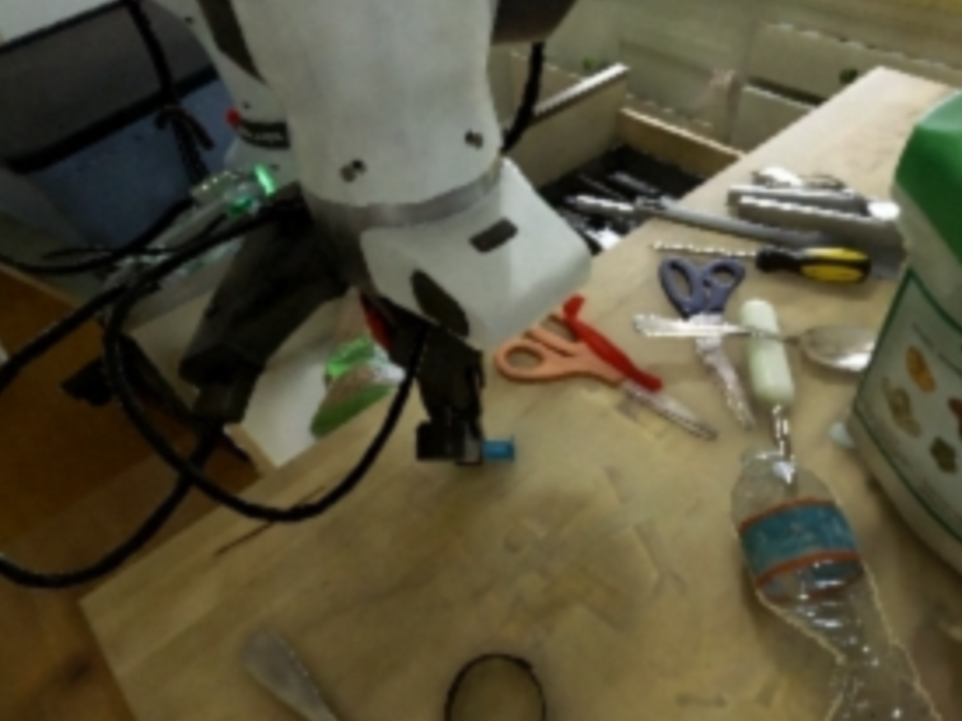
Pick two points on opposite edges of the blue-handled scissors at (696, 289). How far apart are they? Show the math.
True span ≈ 6.1 cm
Endpoints: (661, 287), (730, 291)
Apparent span = √((730 − 661)² + (291 − 287)²) = 69 px
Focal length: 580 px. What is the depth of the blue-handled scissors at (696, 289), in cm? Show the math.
Depth = focal length × true span / apparent span = 580 × 6.1 / 69 = 51.3 cm
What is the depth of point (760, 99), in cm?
129.9
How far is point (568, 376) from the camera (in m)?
0.47
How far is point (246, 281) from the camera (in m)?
0.26
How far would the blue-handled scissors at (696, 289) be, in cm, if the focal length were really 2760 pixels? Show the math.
Depth = focal length × true span / apparent span = 2760 × 6.1 / 69 = 244.0 cm
